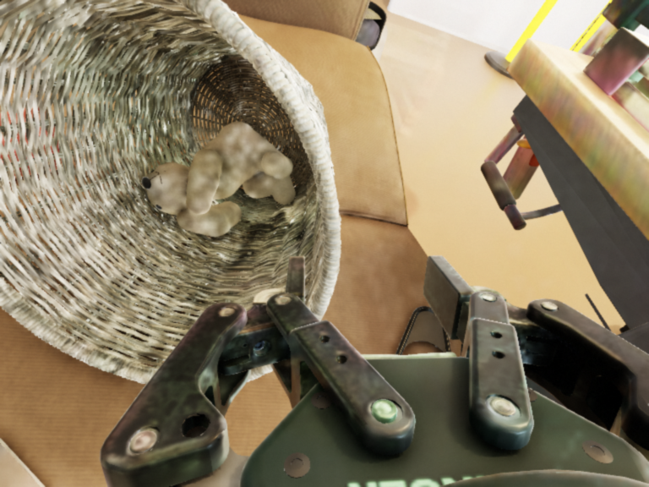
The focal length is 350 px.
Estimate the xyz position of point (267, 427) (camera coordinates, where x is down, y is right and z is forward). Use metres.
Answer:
(0.161, -0.050, 0.308)

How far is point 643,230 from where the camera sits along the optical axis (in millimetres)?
238

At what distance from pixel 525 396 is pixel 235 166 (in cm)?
37.1

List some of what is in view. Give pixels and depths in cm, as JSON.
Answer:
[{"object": "stuffed toy", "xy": [171, 181], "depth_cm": 35.6}, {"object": "grey wicker basket", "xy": [122, 27], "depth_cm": 26.0}]

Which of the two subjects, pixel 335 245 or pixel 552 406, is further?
pixel 335 245

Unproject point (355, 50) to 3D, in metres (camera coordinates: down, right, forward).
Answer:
(-0.421, 0.067, 0.768)

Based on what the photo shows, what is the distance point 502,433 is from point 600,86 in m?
0.347

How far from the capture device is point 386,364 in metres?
0.096

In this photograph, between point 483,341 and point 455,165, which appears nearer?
point 483,341

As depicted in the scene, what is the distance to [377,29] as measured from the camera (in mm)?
1428

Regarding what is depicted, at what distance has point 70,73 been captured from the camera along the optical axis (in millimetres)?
279

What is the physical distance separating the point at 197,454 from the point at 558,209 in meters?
0.386

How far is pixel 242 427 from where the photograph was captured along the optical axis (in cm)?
30.3

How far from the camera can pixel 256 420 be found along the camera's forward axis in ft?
1.014

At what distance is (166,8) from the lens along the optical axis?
0.221 m

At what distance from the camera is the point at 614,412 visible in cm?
10.3

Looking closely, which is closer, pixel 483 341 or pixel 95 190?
pixel 483 341

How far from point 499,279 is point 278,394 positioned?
1.086m
